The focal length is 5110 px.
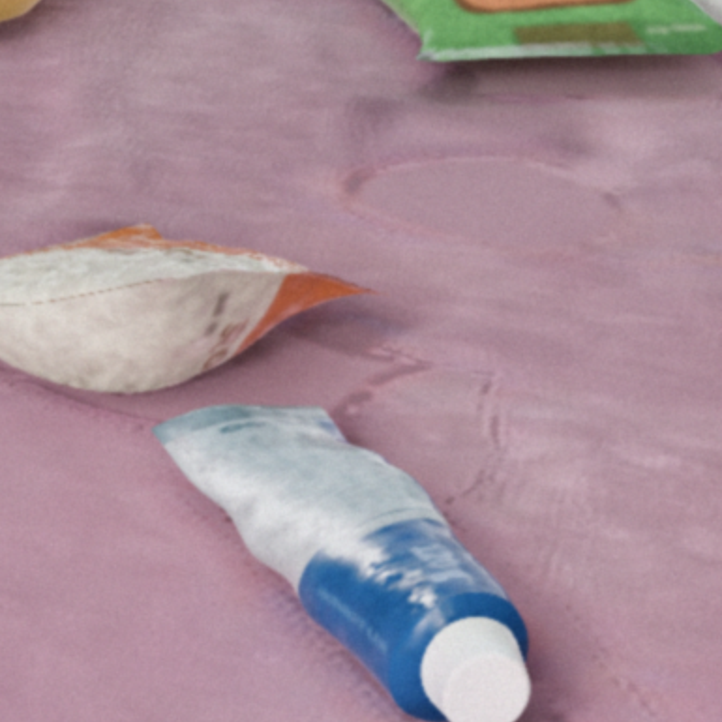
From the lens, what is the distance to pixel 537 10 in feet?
5.45

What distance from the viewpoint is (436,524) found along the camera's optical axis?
4.131ft

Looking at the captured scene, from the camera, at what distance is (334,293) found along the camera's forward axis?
1.42 m

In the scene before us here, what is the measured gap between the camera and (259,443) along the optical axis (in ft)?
4.35

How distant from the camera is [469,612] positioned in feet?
3.97

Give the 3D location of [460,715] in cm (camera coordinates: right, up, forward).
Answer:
(2.3, -8.3, 120.1)

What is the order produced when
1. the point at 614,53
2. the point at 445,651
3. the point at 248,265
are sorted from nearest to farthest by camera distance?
the point at 445,651 < the point at 248,265 < the point at 614,53

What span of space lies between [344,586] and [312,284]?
184mm

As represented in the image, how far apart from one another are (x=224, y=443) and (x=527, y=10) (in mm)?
370

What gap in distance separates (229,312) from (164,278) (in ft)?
0.13

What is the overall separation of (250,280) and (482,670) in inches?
8.48

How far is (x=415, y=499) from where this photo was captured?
127.4 centimetres

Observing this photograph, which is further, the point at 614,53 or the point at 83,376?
the point at 614,53

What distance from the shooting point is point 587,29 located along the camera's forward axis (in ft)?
5.43

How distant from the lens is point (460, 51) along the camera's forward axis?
1.64 metres

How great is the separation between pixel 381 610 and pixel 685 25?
48.1cm

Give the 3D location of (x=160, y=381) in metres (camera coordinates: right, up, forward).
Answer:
(-0.055, -0.006, 1.390)

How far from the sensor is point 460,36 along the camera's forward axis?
5.412 feet

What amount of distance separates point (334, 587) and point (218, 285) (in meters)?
0.15

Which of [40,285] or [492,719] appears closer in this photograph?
[492,719]

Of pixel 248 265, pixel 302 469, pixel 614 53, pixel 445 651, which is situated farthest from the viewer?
pixel 614 53

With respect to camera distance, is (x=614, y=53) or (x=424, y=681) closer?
(x=424, y=681)

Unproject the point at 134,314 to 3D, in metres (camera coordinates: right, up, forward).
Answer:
(-0.061, 0.013, 1.364)
